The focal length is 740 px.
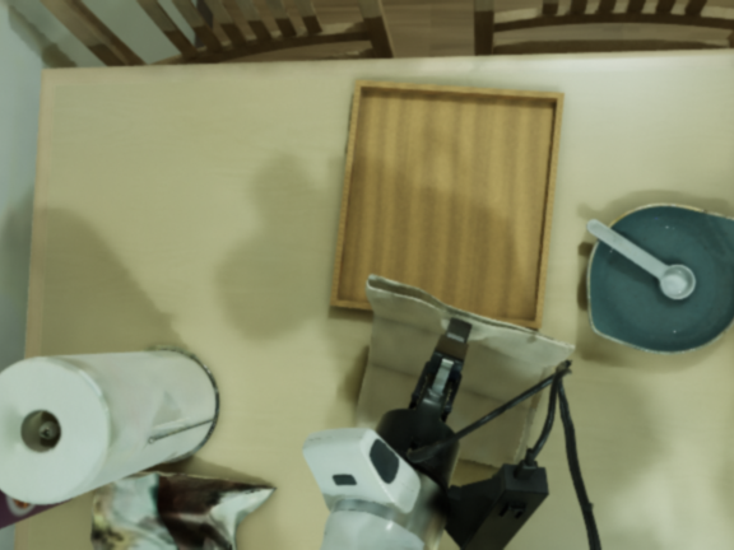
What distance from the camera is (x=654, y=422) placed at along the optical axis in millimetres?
912

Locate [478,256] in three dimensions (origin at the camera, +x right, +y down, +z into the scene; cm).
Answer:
(14.4, -2.4, 95.2)

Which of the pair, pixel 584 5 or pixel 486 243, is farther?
pixel 584 5

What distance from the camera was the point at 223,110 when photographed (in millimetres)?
1028

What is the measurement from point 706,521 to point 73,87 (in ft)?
3.366

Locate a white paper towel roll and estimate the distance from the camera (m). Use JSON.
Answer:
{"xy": [7, 424], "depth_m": 0.731}

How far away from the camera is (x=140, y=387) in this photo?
2.625 feet

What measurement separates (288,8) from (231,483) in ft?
4.188

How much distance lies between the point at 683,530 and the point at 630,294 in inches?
11.54

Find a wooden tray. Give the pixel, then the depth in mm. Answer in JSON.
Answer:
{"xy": [356, 99], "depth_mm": 974}

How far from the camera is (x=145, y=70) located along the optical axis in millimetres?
1051

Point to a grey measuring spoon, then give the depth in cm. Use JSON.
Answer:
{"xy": [670, 283], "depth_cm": 91.0}

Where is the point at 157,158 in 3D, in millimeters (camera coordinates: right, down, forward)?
(-294, -164, 1038)

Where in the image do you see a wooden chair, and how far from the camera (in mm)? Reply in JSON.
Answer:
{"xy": [212, 52], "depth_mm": 1291}

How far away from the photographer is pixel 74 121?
1062mm

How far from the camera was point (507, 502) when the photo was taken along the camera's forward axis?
545mm

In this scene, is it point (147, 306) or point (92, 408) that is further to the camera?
point (147, 306)

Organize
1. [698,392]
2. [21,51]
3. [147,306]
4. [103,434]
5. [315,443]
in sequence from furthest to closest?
[21,51] → [147,306] → [698,392] → [103,434] → [315,443]

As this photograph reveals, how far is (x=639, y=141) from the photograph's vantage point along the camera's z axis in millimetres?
939

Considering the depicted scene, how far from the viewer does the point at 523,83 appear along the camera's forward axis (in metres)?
0.967

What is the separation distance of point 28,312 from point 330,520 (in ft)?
2.245
